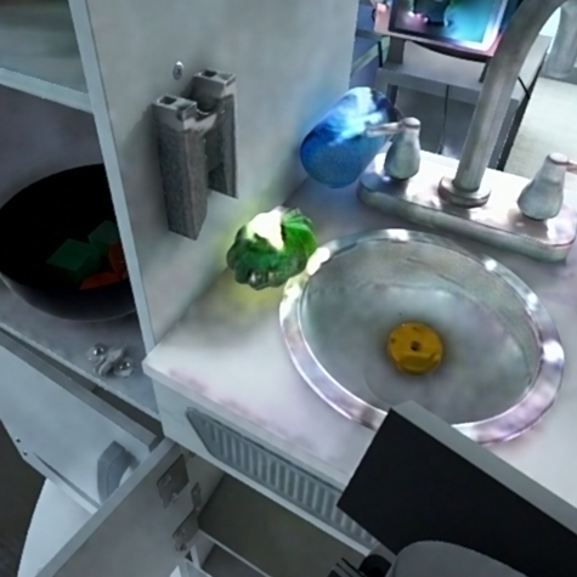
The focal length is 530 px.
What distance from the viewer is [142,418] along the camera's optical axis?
70.0cm

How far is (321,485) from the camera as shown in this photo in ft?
0.978

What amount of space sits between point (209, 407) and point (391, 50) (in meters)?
1.651

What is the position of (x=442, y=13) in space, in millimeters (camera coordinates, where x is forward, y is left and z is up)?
(1423, -430, 766)

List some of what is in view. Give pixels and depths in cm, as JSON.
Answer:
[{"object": "yellow round toy block", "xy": [407, 355], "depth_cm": 38.1}]

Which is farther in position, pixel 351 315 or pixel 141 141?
pixel 351 315

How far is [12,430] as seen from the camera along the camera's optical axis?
59.6cm

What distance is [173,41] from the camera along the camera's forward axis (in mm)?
220

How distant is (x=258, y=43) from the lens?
0.286m

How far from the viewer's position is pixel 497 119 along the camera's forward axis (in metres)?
0.349

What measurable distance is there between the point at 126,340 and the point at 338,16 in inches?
11.70

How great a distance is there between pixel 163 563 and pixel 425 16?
1486mm

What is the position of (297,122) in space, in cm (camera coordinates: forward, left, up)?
(37.8, -0.6, 12.3)

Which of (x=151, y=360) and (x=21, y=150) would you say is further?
(x=21, y=150)

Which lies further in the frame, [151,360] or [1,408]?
[1,408]

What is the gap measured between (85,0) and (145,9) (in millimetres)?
32

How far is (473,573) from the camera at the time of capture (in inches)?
3.11

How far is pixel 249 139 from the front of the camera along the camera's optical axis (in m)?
0.321
